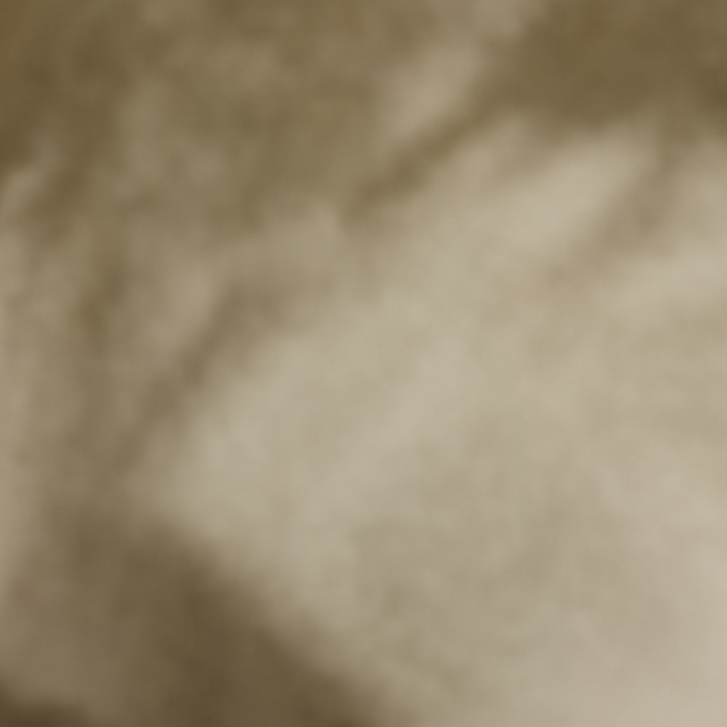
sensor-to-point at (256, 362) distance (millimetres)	134
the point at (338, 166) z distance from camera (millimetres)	129
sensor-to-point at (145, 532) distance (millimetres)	148
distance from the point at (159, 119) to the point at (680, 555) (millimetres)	149
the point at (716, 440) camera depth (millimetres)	91
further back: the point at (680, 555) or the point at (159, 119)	point at (159, 119)
